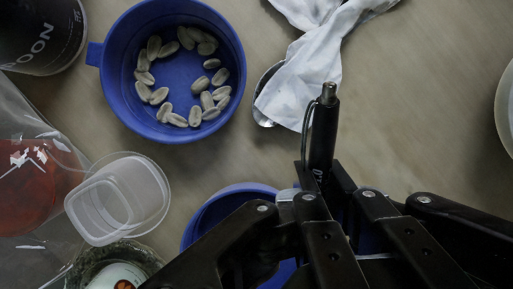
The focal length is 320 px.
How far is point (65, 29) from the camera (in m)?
0.249
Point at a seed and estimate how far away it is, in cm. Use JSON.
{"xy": [173, 46], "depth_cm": 27.3}
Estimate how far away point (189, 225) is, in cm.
24.8
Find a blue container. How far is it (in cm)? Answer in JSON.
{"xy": [131, 27], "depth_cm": 25.0}
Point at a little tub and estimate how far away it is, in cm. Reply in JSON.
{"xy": [105, 213], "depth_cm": 23.2}
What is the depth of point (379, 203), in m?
0.117
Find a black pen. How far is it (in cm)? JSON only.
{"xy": [324, 121], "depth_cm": 13.1}
